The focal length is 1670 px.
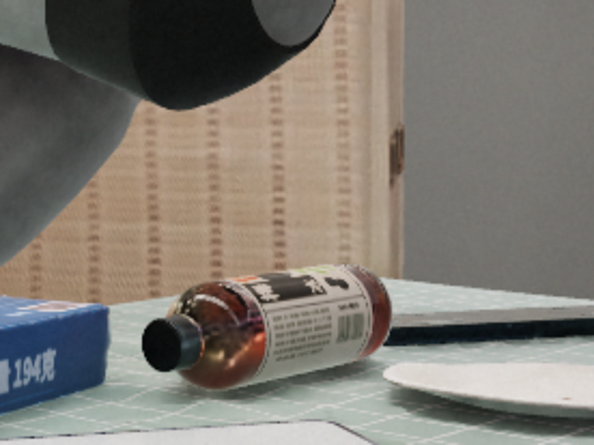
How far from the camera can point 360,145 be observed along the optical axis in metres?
1.552

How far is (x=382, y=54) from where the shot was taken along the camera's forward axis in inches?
60.26

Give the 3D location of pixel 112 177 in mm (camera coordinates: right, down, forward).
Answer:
(-178, -44, 1620)

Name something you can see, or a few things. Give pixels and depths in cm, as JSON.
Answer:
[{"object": "white plate", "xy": [521, 394], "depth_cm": 96.1}, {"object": "brown drink bottle", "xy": [259, 349], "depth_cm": 94.4}]

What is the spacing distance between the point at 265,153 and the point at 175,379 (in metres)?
0.598

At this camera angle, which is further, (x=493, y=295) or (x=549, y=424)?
(x=493, y=295)

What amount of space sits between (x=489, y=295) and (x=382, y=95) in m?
0.230

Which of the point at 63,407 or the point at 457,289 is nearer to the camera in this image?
the point at 63,407

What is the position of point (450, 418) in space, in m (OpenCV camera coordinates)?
(0.082, 0.105, 0.899)

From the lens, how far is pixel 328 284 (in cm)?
101.3

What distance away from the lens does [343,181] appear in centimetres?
155.8

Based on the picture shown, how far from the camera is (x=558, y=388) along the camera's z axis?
3.227 feet

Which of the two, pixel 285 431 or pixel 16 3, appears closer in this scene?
pixel 16 3

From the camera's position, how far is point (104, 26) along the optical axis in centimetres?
42.8

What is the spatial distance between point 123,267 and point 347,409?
2.394ft

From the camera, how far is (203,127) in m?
1.593

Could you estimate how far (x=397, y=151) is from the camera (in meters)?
1.534

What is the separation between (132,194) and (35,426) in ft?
2.507
